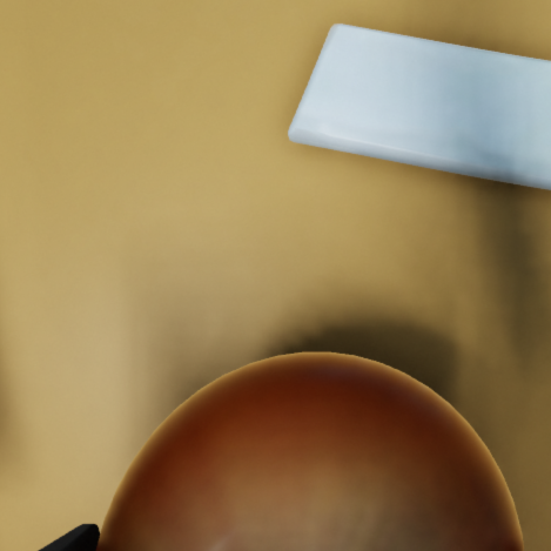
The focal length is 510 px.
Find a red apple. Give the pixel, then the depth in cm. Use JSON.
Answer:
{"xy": [363, 511], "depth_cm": 6.8}

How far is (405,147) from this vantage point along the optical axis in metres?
0.129

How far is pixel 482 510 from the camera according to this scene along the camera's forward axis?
7.3cm

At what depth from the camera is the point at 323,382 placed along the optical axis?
0.082 metres

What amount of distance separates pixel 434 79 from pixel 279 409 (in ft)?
0.309

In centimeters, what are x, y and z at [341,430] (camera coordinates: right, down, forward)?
(1.0, 2.4, 7.4)

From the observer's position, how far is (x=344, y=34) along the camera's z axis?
5.23 inches

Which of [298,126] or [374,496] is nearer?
[374,496]

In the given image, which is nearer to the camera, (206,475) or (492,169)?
(206,475)

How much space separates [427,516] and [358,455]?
0.044 feet

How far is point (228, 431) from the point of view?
0.077 meters

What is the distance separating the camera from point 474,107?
0.128 m

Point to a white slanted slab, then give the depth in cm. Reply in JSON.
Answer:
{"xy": [362, 101], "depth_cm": 13.1}

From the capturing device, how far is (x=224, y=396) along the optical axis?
0.085 meters

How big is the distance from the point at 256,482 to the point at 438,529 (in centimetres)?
2.8

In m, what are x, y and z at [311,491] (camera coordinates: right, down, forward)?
(0.005, 0.031, 0.069)

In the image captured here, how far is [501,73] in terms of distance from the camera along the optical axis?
12.7 centimetres
